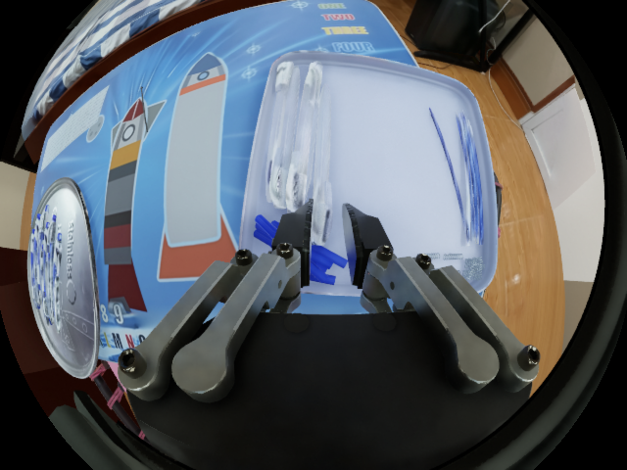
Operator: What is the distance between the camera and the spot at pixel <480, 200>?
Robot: It's 14.3 cm away.
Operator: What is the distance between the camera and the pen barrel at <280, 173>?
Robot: It's 13.8 cm away.
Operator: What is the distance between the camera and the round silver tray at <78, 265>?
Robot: It's 14.3 cm away.
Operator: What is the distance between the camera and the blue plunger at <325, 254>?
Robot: It's 13.9 cm away.
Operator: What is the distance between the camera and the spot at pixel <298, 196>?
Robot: It's 13.0 cm away.
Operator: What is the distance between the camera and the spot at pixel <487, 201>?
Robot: It's 14.0 cm away.
